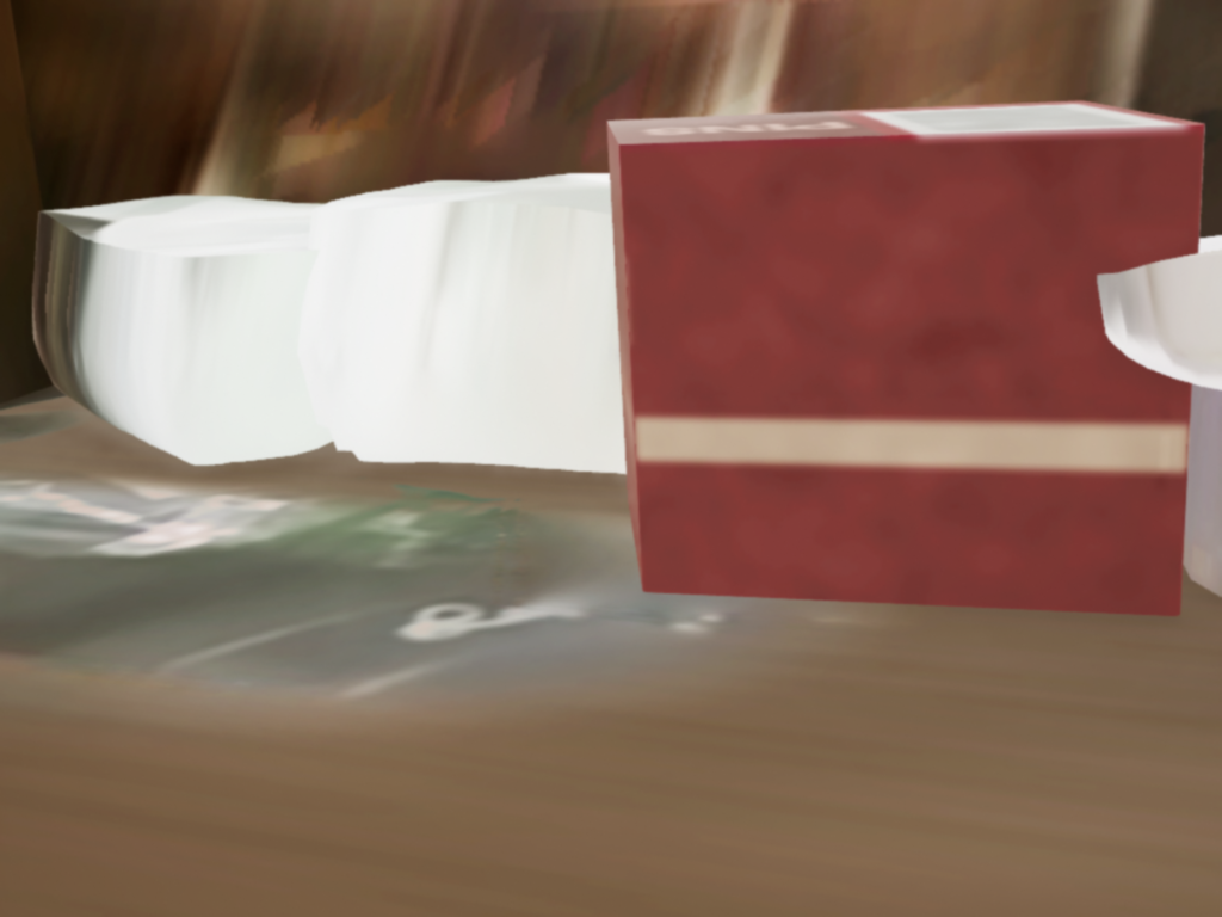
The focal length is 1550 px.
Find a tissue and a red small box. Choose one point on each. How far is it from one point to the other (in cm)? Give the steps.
Tissue: at (117, 307), depth ≈ 28.1 cm
Red small box: at (903, 306), depth ≈ 19.0 cm
Difference in the image plane ≈ 12.6 cm
Depth difference = 28.1 − 19.0 = 9.1 cm
Total distance = √(difference in the image plane² + depth difference²) = √(12.6² + 9.1²) = 15.5 cm
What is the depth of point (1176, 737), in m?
0.163
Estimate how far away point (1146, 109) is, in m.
0.263
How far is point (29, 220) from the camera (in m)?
0.350
